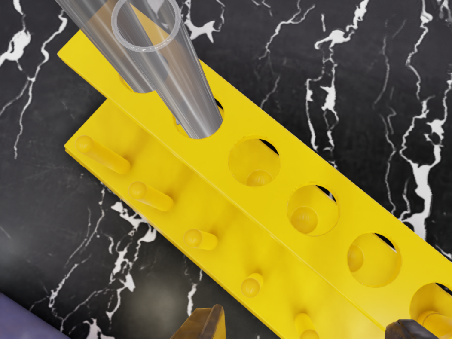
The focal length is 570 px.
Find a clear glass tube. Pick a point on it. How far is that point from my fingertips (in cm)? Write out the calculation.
Where the fingertips would meet: at (305, 308), depth ≈ 11.6 cm
Clear glass tube: at (136, 15), depth ≈ 16.2 cm
Forward = object depth - fingertip depth = 16.2 - 11.6 = 4.6 cm
Right of the fingertips ≈ -4.6 cm
Down from the fingertips ≈ -7.0 cm
Total distance = sqrt(forward^2 + right^2 + down^2) = sqrt(4.6^2 + (-4.6)^2 + (-7.0)^2) = 9.6 cm
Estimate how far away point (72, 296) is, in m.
0.316
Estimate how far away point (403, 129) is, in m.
0.336
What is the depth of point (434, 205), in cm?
32.6
